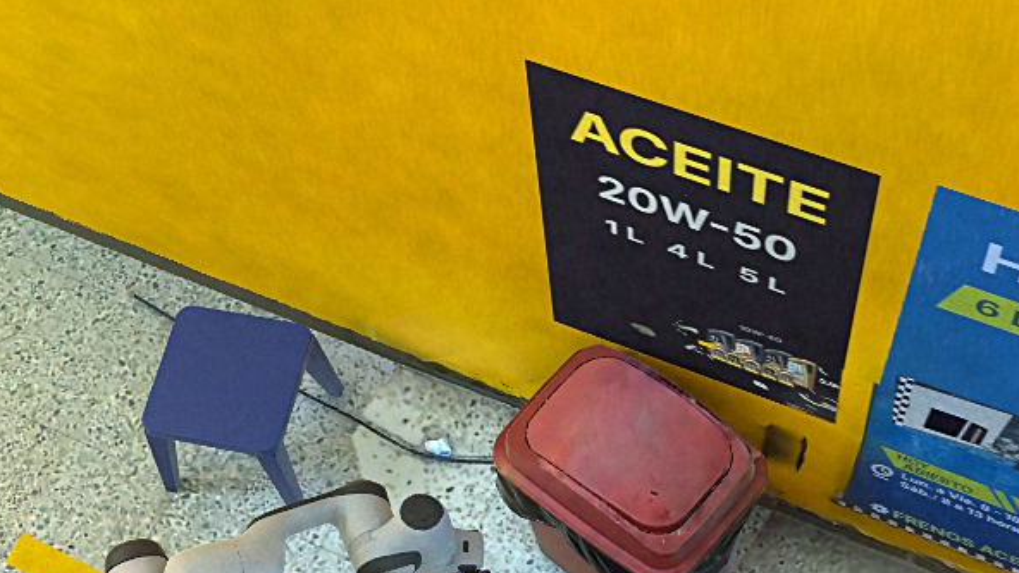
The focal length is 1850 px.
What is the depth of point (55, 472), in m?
3.854
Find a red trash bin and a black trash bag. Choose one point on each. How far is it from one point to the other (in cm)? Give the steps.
Red trash bin: at (682, 456), depth ≈ 304.7 cm
Black trash bag: at (711, 565), depth ≈ 311.5 cm
Gap in the image plane ≈ 19.0 cm
Depth gap = 311.5 − 304.7 = 6.8 cm
Distance = √(gap in the image plane² + depth gap²) = √(19.0² + 6.8²) = 20.2 cm
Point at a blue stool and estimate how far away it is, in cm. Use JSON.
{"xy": [240, 389], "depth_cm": 353.4}
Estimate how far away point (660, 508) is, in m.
3.028
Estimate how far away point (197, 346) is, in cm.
358.7
